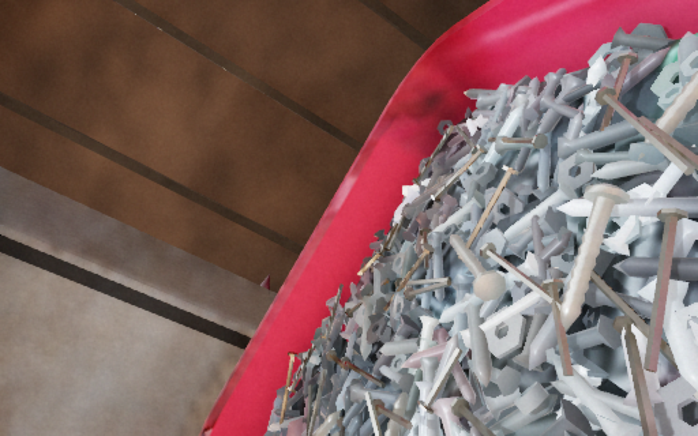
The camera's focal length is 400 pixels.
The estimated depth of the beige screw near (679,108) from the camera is 69 millimetres.
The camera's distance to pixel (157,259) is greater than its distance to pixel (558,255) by 392 millimetres.
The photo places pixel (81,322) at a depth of 392 millimetres.
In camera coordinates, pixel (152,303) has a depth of 403 millimetres.
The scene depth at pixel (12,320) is 378 millimetres.
